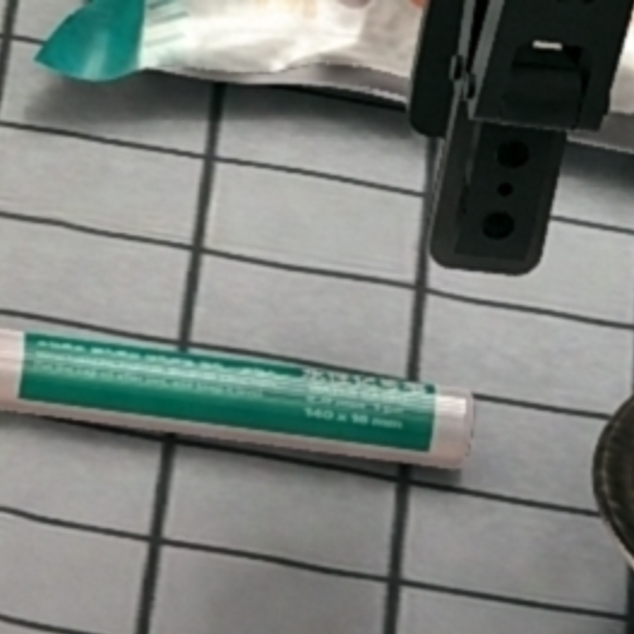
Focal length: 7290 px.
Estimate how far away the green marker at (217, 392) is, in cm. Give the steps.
Real size ≈ 1.6 cm
Edges: (211, 437), (222, 357)
Size in pixels = sqrt((222 - 211)^2 + (437 - 357)^2) = 81 px
Depth = focal length * real size / size in pixels = 7290 * 1.6 / 81 = 144.0 cm
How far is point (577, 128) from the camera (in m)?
1.361
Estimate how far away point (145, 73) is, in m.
1.597
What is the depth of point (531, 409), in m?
1.510
